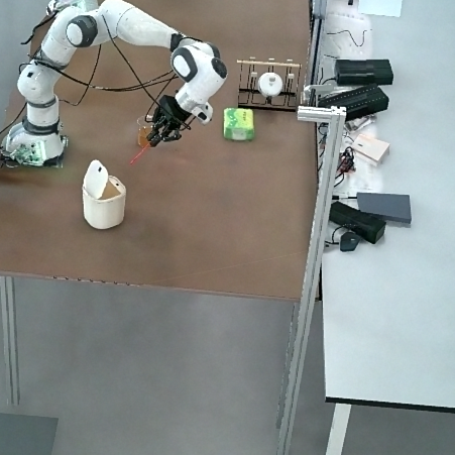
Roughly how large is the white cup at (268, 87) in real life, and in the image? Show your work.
Physical size: about 9.9 cm
Edges: (260, 93), (281, 79)
Size in pixels = sqrt((281 - 260)^2 + (93 - 79)^2) = 25 px
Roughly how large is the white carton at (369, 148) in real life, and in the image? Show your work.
Physical size: about 12.6 cm
Edges: (355, 141), (385, 156)
Size in pixels = sqrt((385 - 355)^2 + (156 - 141)^2) = 34 px
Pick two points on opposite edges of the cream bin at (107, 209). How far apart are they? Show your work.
Physical size: about 14.4 cm
Edges: (82, 194), (125, 194)
Size in pixels = 125 - 82 = 43 px
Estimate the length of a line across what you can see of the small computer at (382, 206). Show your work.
Physical size: about 18.3 cm
Edges: (358, 205), (410, 209)
Size in pixels = sqrt((410 - 358)^2 + (209 - 205)^2) = 52 px
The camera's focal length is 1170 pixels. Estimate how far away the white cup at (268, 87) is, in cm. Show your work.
Distance from the camera = focal length * physical size / size in pixels = 1170 * 9.9 / 25 = 463.3 cm
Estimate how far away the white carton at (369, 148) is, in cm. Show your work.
Distance from the camera = focal length * physical size / size in pixels = 1170 * 12.6 / 34 = 433.6 cm
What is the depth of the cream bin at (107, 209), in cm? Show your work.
Distance from the camera = focal length * physical size / size in pixels = 1170 * 14.4 / 43 = 391.8 cm
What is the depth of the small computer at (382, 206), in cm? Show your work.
Distance from the camera = focal length * physical size / size in pixels = 1170 * 18.3 / 52 = 411.8 cm
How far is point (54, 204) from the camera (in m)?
4.067
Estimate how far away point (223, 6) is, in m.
5.230
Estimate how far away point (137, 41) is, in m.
3.732
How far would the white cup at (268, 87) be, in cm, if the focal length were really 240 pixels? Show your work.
Distance from the camera = focal length * physical size / size in pixels = 240 * 9.9 / 25 = 95.0 cm
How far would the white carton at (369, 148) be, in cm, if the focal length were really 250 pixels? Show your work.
Distance from the camera = focal length * physical size / size in pixels = 250 * 12.6 / 34 = 92.6 cm
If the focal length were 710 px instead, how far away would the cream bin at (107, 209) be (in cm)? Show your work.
Distance from the camera = focal length * physical size / size in pixels = 710 * 14.4 / 43 = 237.8 cm
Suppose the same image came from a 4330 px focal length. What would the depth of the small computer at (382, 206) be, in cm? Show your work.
Distance from the camera = focal length * physical size / size in pixels = 4330 * 18.3 / 52 = 1523.8 cm
